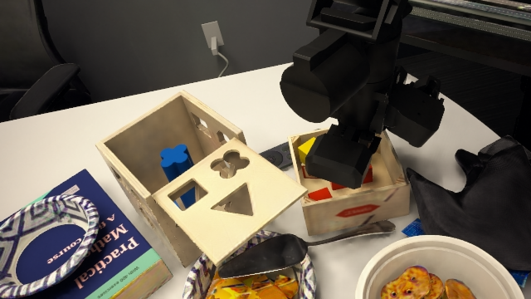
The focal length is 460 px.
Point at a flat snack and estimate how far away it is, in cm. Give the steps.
Location: (421, 286)
Opposite edges: (389, 281), (429, 281)
Size in the image = 429 - 389 = 40 px
True size: about 4.1 cm
Distance = focal length * true size / size in the image = 460 * 4.1 / 40 = 47.1 cm
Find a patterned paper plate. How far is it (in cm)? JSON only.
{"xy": [75, 208], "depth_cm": 62.4}
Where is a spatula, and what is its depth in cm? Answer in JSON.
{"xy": [284, 245], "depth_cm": 54.8}
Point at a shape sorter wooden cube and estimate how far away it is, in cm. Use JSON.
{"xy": [134, 169], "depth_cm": 64.2}
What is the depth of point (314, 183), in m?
0.656
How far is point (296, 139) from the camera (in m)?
0.645
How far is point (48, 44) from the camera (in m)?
1.438
